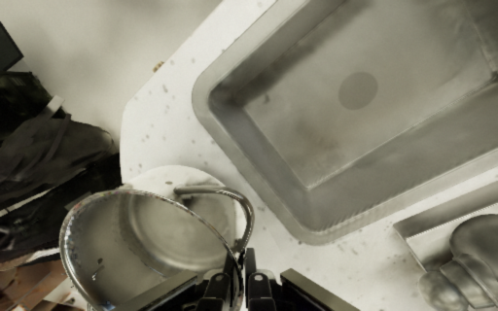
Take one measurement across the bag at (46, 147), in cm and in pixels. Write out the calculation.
True size: about 20.5 cm
Edge pixels: (33, 117), (60, 179)
Apparent size = sqrt((60 - 33)^2 + (179 - 117)^2) = 68 px
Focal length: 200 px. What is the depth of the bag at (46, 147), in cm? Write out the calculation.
Distance from the camera = focal length * true size / apparent size = 200 * 20.5 / 68 = 60.3 cm
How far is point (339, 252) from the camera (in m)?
0.191
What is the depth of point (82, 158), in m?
0.642
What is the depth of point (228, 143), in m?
0.172
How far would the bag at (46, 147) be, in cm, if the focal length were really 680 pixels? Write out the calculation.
Distance from the camera = focal length * true size / apparent size = 680 * 20.5 / 68 = 205.0 cm
